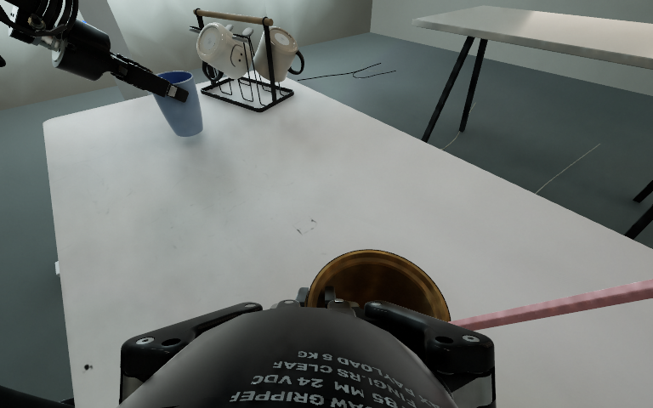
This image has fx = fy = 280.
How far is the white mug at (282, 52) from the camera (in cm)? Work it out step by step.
Real size ≈ 6.6 cm
Endpoints: (272, 54), (299, 51)
Size in the image = √((299 - 272)² + (54 - 51)²) = 27 px
Depth = focal length × real size / size in the image = 280 × 6.6 / 27 = 68.4 cm
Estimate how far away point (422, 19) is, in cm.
138.9
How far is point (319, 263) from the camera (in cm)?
34.9
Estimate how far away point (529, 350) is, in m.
0.271
